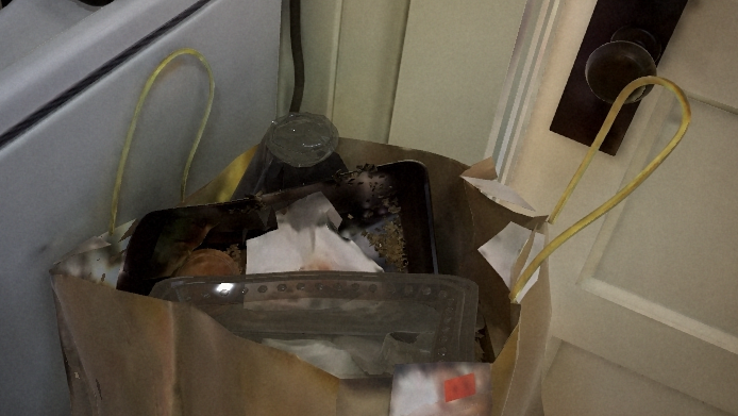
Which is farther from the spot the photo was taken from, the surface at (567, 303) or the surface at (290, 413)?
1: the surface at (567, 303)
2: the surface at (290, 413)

1

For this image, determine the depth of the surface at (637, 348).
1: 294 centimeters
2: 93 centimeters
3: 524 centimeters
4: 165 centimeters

2

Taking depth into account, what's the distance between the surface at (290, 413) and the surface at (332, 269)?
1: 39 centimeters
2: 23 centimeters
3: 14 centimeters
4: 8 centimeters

2

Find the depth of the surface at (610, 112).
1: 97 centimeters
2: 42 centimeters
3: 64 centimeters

2

